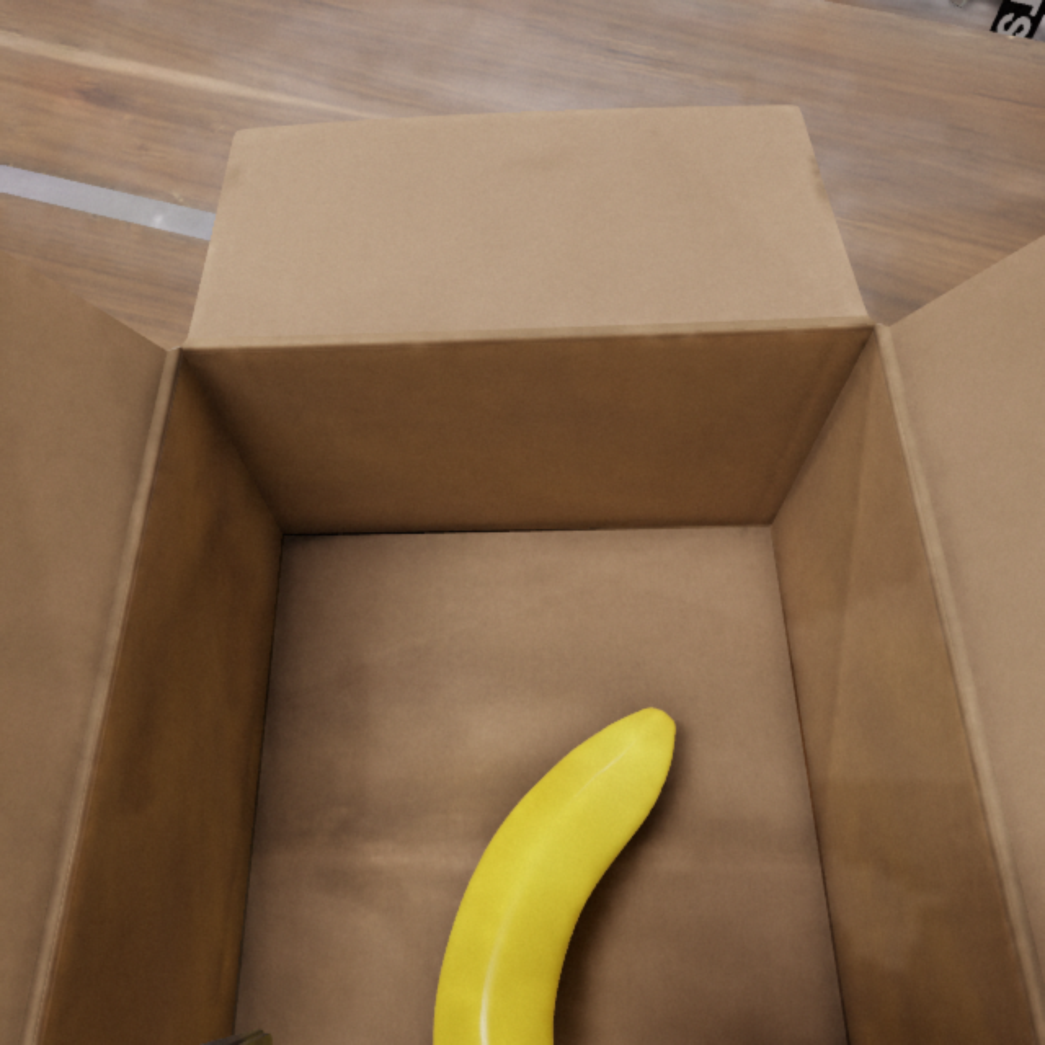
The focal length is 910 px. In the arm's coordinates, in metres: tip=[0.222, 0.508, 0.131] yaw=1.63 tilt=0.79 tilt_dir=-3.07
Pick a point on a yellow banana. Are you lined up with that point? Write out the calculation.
Yellow banana: at (515, 962)
Spot straight below the gripper: (519, 1029)
Gap right in the picture ≈ -0.002 m
Gap up in the picture ≈ 0.017 m
Picture right, in the arm's axes = (cos(yaw), sin(yaw)) = (cos(1.63), sin(1.63)) = (-0.059, 0.998)
Picture up, in the arm's axes = (-sin(yaw), cos(yaw)) = (-0.998, -0.059)
Move = gap right × picture right + gap up × picture up = -0.002 × (-0.059, 0.998) + 0.017 × (-0.998, -0.059) = (-0.017, -0.003) m
New position = tip + move = (0.222, 0.508) + (-0.017, -0.003) = (0.205, 0.505) m
Distance to move = √((-0.017)² + (-0.003)²) = 0.017 m
Lined up (within 0.02 m)? 0.017 < 0.02, so yes
